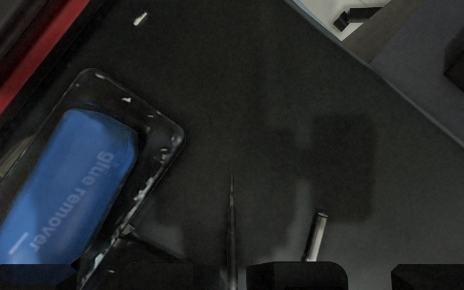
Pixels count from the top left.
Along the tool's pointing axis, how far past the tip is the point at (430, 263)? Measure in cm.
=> approx. 0.6cm
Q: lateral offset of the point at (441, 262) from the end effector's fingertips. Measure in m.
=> right by 0.140m
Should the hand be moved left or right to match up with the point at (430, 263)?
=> right
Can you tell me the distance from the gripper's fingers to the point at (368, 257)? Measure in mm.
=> approx. 92mm
